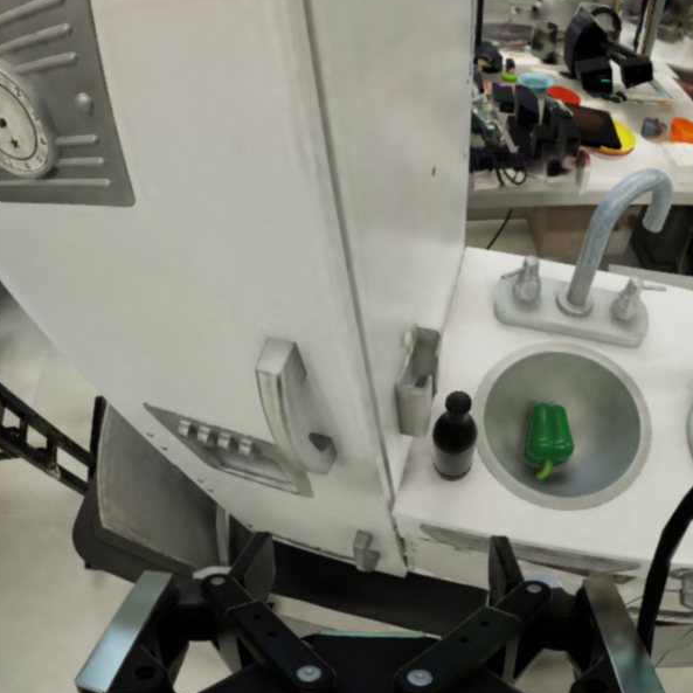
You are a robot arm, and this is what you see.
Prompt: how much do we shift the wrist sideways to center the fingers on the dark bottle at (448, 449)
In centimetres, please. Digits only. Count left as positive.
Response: -4.0

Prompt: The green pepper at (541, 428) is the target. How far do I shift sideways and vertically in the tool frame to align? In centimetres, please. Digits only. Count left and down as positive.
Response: -13.5, 1.5

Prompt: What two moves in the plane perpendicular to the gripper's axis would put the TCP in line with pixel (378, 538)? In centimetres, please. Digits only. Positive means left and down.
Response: 1.7, 14.8

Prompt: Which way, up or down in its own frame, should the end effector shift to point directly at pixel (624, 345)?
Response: up

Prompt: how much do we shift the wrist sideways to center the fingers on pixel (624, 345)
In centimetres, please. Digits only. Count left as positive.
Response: -22.4

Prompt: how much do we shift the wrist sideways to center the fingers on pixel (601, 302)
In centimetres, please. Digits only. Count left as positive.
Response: -20.6

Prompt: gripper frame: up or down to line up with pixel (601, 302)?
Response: up

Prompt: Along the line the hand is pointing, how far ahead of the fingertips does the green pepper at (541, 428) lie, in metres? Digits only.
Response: 0.245

